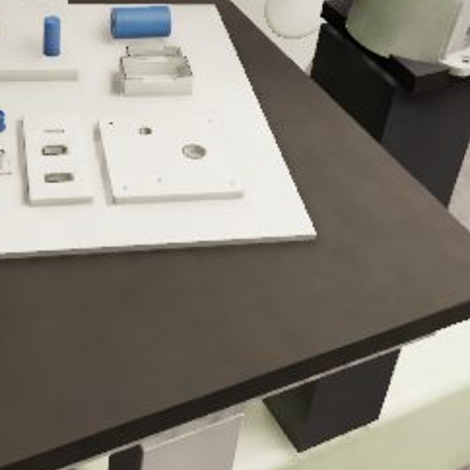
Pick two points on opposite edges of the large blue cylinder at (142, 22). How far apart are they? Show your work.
Real size ≈ 6.1 cm
Edge pixels: (110, 22), (170, 22)
Size in the image = 170 - 110 = 60 px
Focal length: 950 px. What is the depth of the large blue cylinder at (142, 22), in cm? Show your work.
Distance from the camera = focal length × real size / size in the image = 950 × 6.1 / 60 = 96.6 cm
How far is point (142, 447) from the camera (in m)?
0.642
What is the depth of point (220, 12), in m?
1.074
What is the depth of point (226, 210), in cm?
77.8
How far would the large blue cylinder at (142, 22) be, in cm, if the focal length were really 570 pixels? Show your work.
Distance from the camera = focal length × real size / size in the image = 570 × 6.1 / 60 = 58.0 cm
